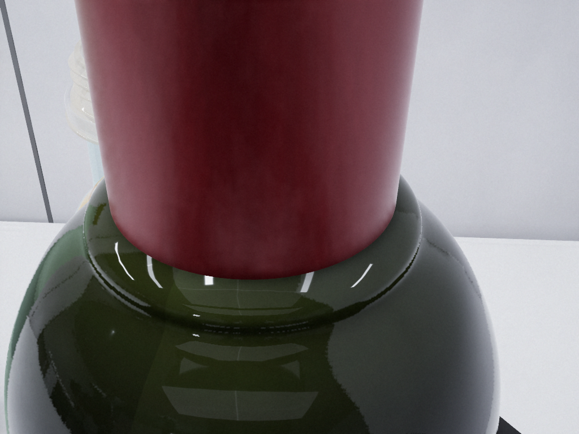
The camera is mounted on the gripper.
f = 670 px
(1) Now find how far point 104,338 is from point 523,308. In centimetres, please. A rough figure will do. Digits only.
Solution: 33
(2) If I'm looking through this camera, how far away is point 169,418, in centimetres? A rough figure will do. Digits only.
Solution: 6
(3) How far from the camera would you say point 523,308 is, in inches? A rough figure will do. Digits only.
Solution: 14
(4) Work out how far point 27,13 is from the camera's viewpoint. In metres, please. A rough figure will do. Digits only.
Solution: 0.33
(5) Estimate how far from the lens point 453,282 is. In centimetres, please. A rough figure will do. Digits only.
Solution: 7
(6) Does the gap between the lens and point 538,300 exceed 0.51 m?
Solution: No
